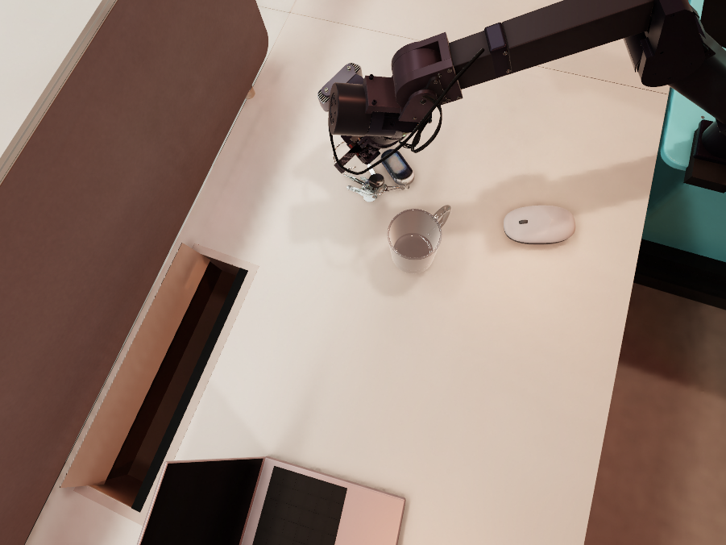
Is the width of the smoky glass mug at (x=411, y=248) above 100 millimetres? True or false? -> False
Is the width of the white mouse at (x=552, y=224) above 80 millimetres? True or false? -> False
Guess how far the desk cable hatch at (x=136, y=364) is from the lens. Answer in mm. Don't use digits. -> Seven hundred seven millimetres
